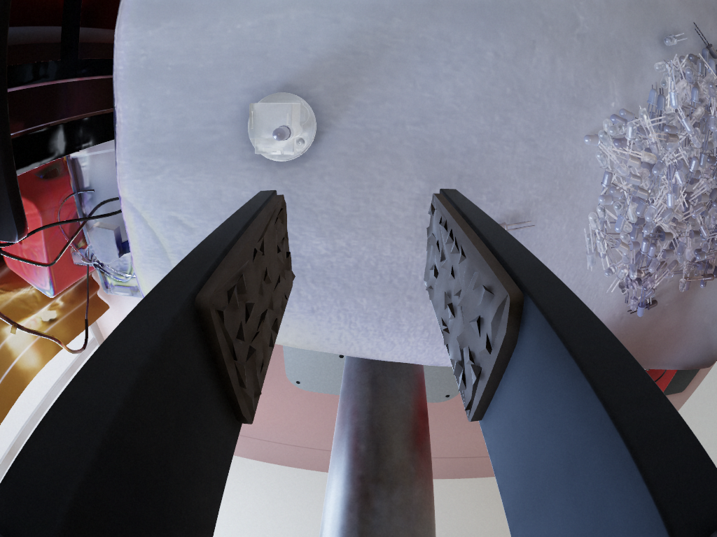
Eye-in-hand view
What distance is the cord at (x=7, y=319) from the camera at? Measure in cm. 27
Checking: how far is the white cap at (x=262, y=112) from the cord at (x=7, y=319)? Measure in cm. 51
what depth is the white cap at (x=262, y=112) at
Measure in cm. 11
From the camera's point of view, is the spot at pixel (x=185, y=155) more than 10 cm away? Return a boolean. True
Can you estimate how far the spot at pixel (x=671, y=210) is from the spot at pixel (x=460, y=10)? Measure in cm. 14
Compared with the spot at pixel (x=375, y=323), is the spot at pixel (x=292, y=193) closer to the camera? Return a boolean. True
